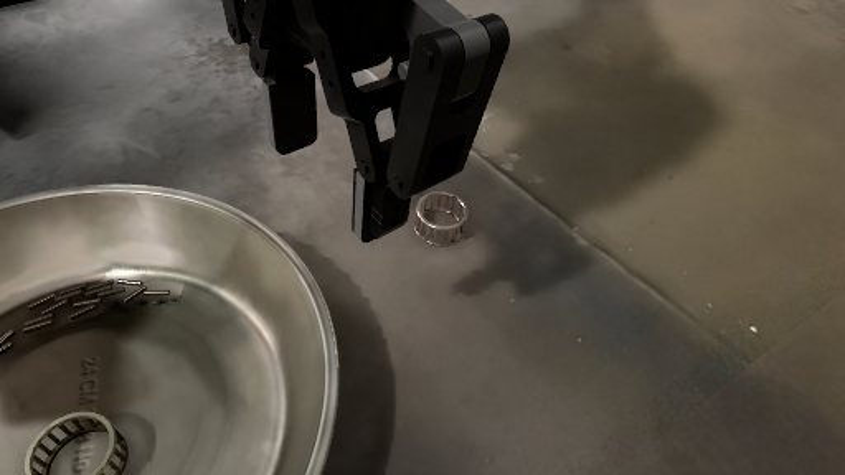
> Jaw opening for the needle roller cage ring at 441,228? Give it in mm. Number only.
32
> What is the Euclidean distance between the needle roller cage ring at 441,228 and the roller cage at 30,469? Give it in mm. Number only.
228
